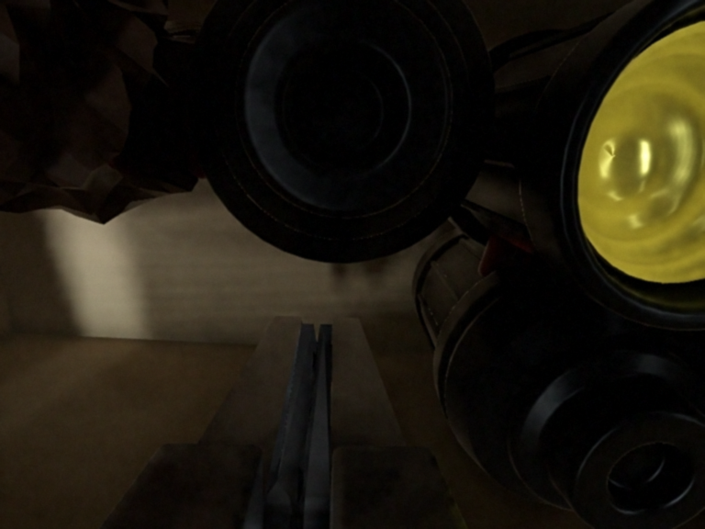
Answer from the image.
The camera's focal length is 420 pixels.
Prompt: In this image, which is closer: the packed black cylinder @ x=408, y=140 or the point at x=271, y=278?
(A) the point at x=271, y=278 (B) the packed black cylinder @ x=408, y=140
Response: (B) the packed black cylinder @ x=408, y=140

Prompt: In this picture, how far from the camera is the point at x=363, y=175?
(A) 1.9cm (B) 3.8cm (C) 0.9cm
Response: (B) 3.8cm

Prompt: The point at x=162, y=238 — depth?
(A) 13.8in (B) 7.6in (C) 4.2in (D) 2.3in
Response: (C) 4.2in

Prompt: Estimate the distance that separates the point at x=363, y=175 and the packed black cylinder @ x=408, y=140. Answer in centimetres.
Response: 0.5cm

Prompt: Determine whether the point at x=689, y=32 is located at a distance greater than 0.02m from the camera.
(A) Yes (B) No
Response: (A) Yes

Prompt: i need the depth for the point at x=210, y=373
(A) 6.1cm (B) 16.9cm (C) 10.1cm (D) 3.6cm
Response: (C) 10.1cm

